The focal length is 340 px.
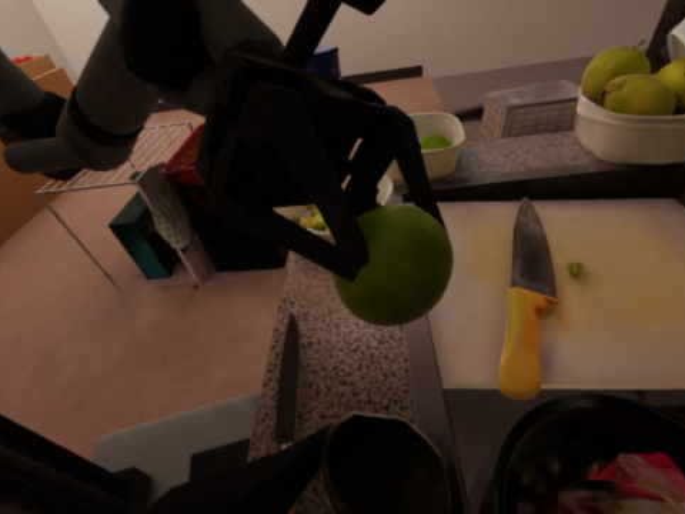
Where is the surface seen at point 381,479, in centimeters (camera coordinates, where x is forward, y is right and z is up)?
(17.2, 2.0, -11.1)

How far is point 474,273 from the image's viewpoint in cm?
37.3

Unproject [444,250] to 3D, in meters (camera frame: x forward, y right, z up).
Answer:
(0.136, 0.040, 0.003)

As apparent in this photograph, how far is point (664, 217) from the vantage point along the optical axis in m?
0.43

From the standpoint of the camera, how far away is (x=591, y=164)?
47.0 centimetres

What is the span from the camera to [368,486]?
169mm

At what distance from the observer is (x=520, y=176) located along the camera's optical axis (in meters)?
0.47

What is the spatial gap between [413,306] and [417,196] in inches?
2.78

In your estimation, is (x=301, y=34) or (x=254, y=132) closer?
(x=254, y=132)

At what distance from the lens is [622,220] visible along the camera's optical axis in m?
0.43

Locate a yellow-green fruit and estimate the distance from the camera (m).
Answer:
[622,96], 0.416 m

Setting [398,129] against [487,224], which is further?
[487,224]

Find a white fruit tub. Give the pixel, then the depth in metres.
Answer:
(667,140), 0.424 metres

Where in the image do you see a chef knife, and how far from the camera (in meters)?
(523, 351), 0.280 meters

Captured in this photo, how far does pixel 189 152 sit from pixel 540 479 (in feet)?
5.23

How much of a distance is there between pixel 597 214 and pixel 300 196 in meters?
0.43

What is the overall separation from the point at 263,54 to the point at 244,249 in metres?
1.43

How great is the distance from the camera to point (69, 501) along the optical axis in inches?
23.09

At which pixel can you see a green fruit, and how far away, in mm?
(406, 279), 128 mm

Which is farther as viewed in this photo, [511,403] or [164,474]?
[164,474]

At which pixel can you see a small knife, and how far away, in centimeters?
[290, 353], 30.2 centimeters

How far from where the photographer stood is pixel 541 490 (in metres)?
0.34

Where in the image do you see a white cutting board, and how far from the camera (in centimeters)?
(660, 259), 38.1 centimeters
